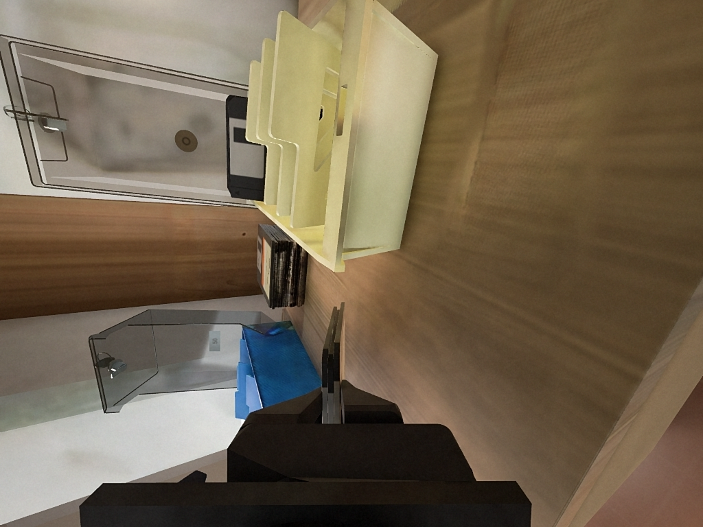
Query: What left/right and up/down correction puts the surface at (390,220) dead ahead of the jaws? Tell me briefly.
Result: 1.4 inches to the right and 4.2 inches up, roughly.
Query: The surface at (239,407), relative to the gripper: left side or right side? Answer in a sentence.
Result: The answer is left.
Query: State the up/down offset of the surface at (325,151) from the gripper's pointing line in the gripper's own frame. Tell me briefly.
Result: 6.2 inches up.
